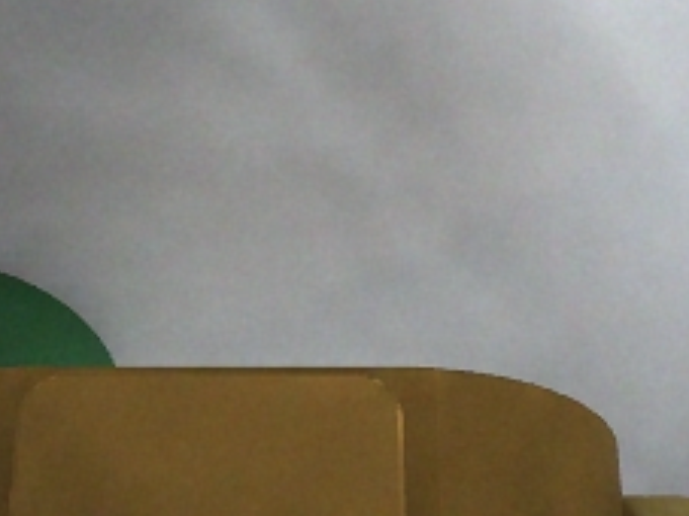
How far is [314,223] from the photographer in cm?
20.2

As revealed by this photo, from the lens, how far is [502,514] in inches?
4.97

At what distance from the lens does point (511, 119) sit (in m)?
0.19

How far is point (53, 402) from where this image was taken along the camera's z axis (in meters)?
0.12

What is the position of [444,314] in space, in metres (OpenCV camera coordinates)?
(0.012, 0.007, 0.209)

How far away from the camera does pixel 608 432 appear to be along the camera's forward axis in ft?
0.46

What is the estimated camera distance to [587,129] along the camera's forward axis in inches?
7.45

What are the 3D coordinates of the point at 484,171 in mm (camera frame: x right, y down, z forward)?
(15, -9, 195)

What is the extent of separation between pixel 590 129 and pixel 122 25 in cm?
5.1

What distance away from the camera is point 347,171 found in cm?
19.7

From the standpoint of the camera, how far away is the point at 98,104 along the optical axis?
19.5cm

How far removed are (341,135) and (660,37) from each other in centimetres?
3.6

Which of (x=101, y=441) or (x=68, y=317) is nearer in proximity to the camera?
(x=101, y=441)

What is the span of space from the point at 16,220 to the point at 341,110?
1.69 inches

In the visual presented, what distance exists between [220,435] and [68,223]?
0.296 feet

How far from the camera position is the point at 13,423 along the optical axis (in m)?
0.13

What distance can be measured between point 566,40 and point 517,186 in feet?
0.07

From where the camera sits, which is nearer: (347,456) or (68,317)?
(347,456)

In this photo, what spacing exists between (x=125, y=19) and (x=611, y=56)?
0.05 meters

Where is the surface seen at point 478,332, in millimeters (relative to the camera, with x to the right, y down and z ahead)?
(16, 9, 210)
